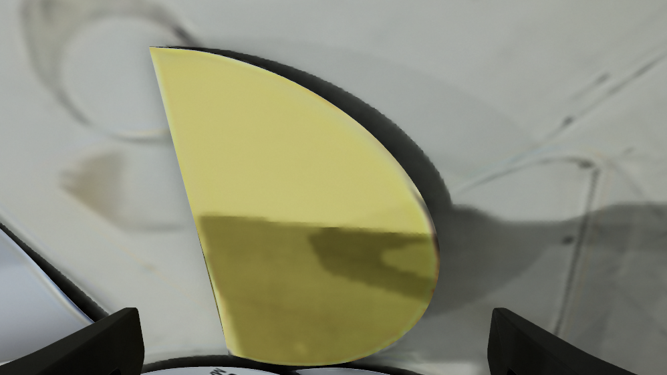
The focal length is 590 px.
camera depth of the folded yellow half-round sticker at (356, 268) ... 6 inches.
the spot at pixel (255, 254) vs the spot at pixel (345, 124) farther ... The spot at pixel (255, 254).
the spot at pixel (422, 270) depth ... 6 inches.
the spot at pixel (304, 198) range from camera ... 6 inches.
